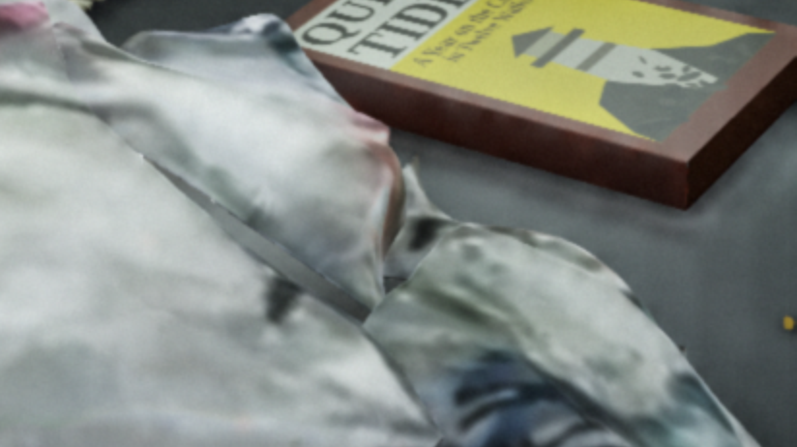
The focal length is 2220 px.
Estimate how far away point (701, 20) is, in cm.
83.1
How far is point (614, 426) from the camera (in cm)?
62.5
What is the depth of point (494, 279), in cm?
66.4
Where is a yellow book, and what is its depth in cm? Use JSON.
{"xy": [707, 86], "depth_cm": 78.9}
